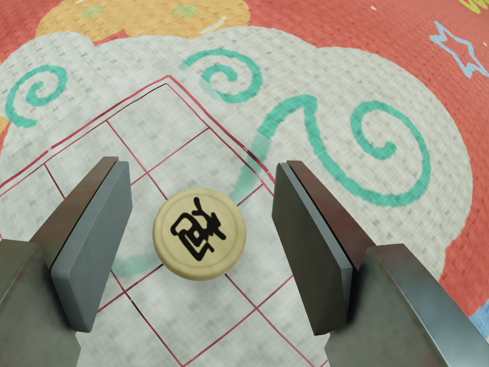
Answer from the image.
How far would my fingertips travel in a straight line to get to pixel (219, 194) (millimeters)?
approx. 14 millimeters
